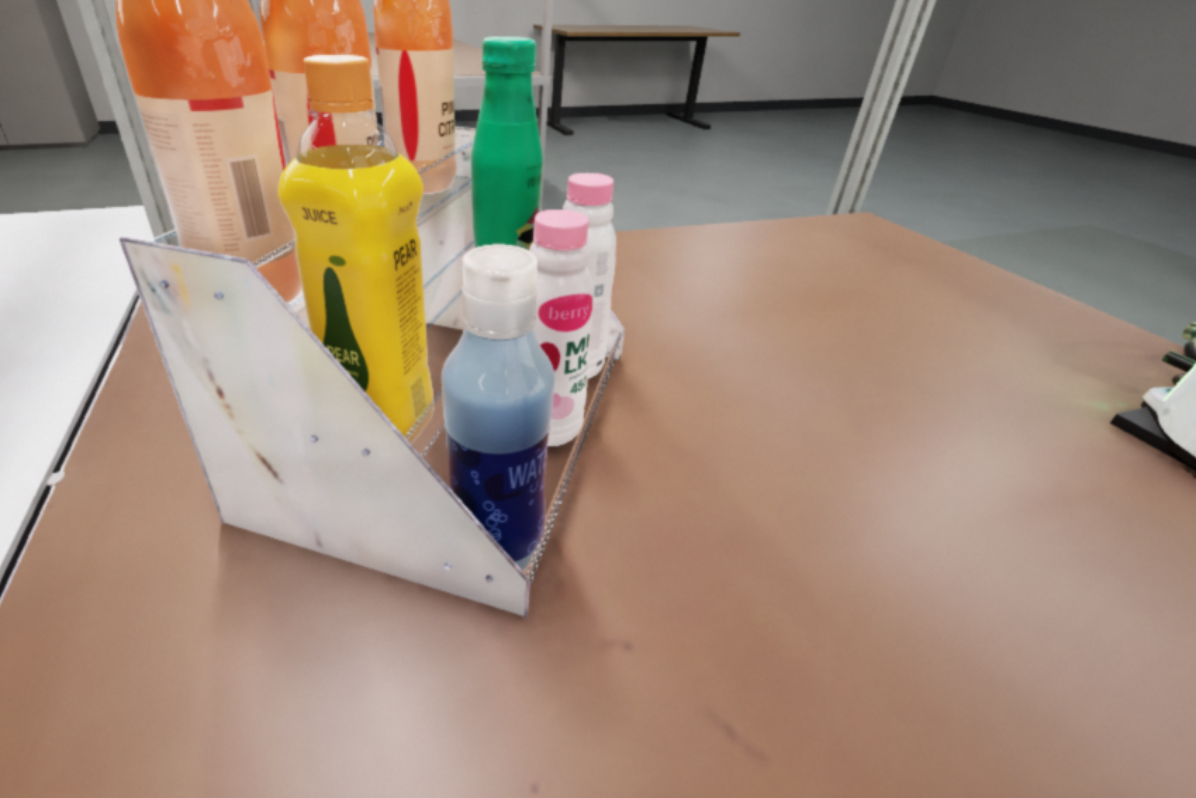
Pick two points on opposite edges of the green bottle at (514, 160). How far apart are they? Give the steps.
Actual size ≈ 6.4 cm
Edge pixels: (469, 159), (543, 162)
Size in pixels = sqrt((543 - 469)^2 + (162 - 159)^2) = 74 px
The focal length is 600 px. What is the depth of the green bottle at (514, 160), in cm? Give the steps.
Depth = focal length * actual size / size in pixels = 600 * 6.4 / 74 = 51.9 cm
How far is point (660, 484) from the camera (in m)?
0.491
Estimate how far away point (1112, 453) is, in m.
0.540
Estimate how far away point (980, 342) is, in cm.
70.3
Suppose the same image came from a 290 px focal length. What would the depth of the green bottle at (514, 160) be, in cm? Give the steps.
Depth = focal length * actual size / size in pixels = 290 * 6.4 / 74 = 25.1 cm
